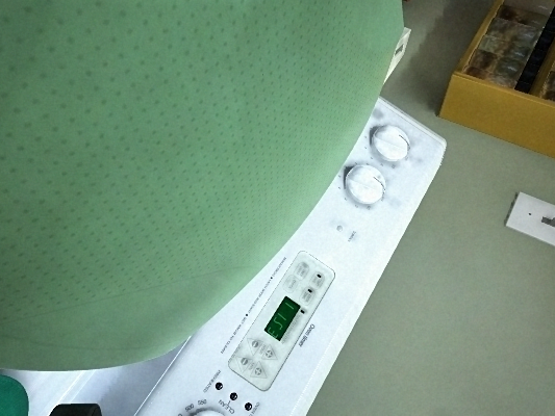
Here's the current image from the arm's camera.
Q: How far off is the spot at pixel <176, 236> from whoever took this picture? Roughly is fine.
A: Around 0.13 m
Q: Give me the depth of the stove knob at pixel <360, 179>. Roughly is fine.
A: Around 0.52 m
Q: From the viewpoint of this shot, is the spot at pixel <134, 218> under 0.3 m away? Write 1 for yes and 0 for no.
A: 1
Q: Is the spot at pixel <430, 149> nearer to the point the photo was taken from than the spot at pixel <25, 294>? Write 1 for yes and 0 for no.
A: 0
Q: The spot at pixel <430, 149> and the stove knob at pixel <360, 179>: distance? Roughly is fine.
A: Around 0.13 m
